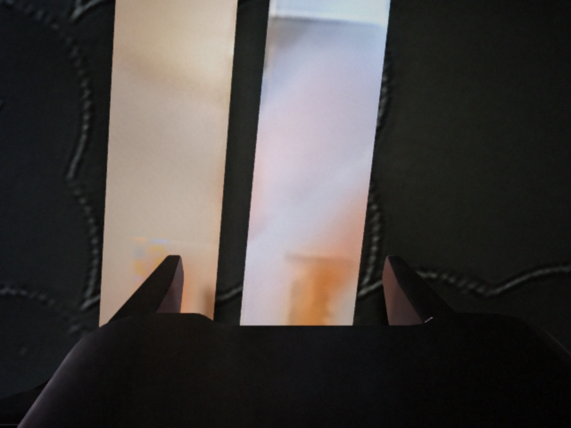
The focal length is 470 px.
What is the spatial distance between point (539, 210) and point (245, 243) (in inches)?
4.58

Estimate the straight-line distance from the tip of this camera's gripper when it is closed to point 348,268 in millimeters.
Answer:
43

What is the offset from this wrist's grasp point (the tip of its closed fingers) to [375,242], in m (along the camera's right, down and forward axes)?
(0.037, -0.006, 0.037)

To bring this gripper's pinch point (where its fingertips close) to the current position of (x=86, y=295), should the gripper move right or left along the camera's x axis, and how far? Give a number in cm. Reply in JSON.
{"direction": "left", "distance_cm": 8.2}

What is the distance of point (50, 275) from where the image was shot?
0.192 m

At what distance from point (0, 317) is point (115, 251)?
0.059 metres

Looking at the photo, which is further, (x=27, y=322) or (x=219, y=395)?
(x=27, y=322)

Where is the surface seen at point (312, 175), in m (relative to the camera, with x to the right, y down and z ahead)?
(0.010, -0.015, 0.182)

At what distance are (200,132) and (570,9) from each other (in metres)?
0.145

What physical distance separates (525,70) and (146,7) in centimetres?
14.4

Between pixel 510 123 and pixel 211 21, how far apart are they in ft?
0.393

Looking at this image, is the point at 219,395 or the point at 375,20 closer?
the point at 219,395

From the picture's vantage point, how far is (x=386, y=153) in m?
0.185

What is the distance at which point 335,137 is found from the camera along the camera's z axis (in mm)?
180

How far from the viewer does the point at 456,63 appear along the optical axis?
0.591ft

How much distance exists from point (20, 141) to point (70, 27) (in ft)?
0.161

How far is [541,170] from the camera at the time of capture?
7.31 inches

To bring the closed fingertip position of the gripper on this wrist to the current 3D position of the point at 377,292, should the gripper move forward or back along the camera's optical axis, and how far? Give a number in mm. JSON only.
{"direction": "forward", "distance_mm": 40}

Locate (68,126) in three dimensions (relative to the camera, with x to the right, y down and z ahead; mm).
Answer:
(-87, -35, 185)

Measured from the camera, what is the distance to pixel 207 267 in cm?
18.7

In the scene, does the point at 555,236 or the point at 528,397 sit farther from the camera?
the point at 555,236

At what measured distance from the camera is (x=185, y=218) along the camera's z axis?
184mm

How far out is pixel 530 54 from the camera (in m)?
0.180

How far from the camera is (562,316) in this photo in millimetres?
193

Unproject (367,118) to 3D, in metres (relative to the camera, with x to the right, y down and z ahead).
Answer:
(0.031, -0.036, 0.180)
